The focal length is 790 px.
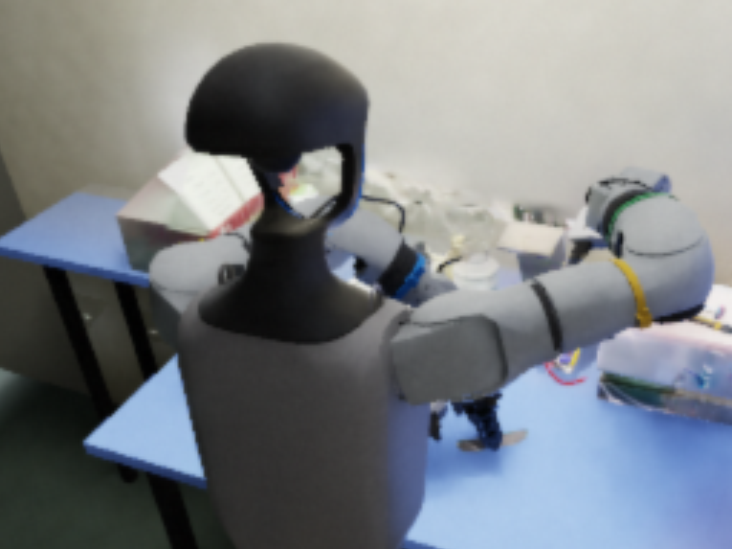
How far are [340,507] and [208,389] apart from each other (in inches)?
5.83

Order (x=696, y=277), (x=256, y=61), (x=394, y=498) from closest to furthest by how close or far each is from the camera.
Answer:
(x=256, y=61) < (x=696, y=277) < (x=394, y=498)

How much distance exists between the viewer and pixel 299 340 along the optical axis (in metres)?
0.603

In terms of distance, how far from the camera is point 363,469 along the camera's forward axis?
0.623 m

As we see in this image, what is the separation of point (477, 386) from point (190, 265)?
28.9cm

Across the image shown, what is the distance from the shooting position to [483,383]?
610 mm

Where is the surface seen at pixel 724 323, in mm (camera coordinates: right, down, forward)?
(449, 61, 986)

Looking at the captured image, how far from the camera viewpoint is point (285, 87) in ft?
1.821

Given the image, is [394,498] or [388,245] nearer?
[394,498]

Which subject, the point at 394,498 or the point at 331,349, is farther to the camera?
the point at 394,498

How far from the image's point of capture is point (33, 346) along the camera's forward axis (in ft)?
7.696

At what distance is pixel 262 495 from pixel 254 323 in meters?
0.169

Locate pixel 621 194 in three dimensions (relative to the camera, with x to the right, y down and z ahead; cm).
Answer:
(23.4, -7.2, 74.0)

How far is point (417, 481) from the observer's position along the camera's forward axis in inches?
27.67

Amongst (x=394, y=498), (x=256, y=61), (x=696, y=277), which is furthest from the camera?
(x=394, y=498)

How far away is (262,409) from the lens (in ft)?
2.093

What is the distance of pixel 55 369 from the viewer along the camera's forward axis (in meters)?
2.356

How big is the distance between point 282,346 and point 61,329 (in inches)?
70.99

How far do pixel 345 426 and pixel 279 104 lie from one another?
24.0 cm

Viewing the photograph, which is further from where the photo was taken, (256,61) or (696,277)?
(696,277)

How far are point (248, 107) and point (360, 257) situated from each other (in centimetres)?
31.9

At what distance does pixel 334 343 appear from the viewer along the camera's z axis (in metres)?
0.600

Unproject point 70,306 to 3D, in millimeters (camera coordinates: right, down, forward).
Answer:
(-641, 71, 1743)
